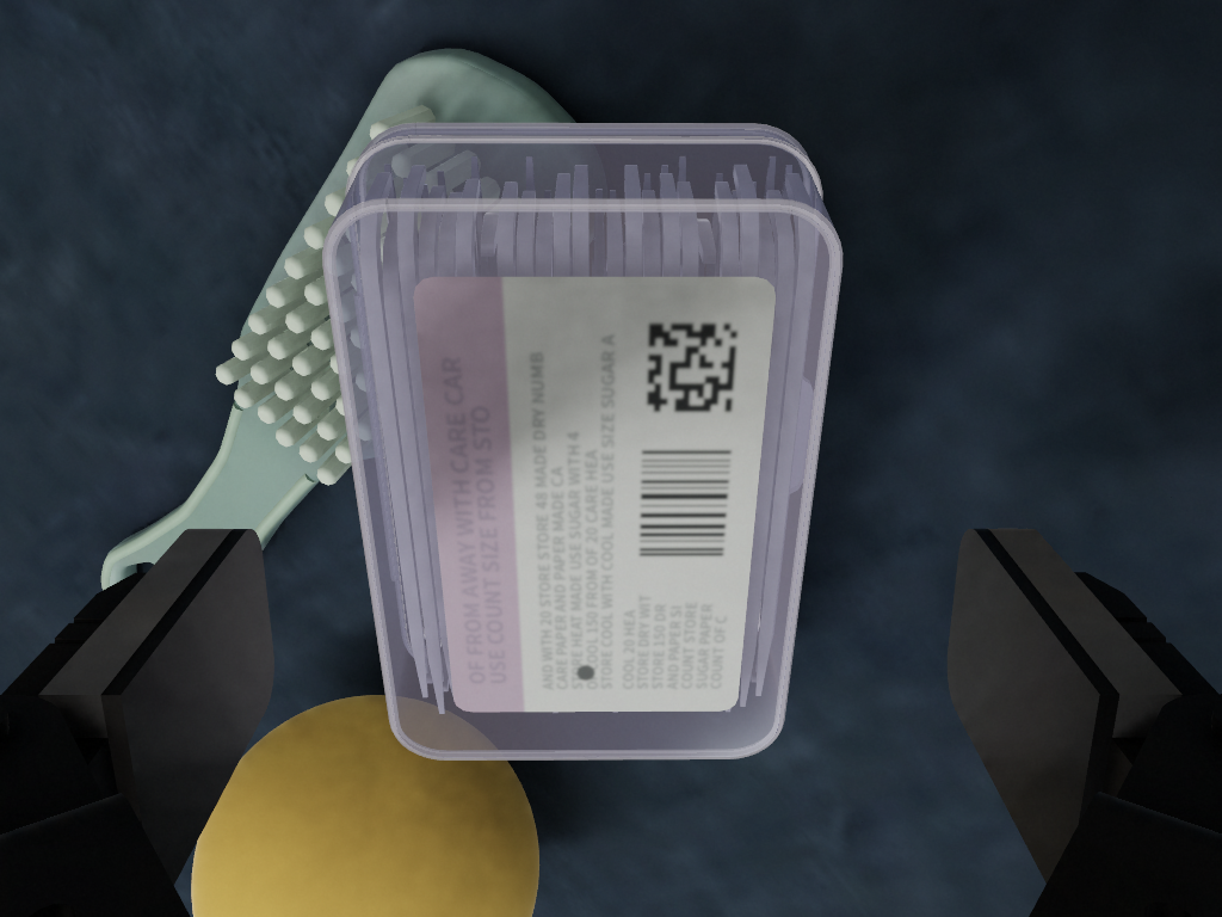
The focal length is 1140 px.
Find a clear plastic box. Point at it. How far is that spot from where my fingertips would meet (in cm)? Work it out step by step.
Where the fingertips would meet: at (610, 592), depth ≈ 13.3 cm
Clear plastic box: at (645, 426), depth ≈ 13.8 cm
Forward = object depth - fingertip depth = 13.8 - 13.3 = 0.5 cm
Right of the fingertips ≈ 0.4 cm
Down from the fingertips ≈ -1.9 cm
Straight-line distance = sqrt(forward^2 + right^2 + down^2) = sqrt(0.5^2 + 0.4^2 + (-1.9)^2) = 2.0 cm
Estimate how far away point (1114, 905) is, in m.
0.061
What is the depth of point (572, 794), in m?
0.237
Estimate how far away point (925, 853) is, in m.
0.205
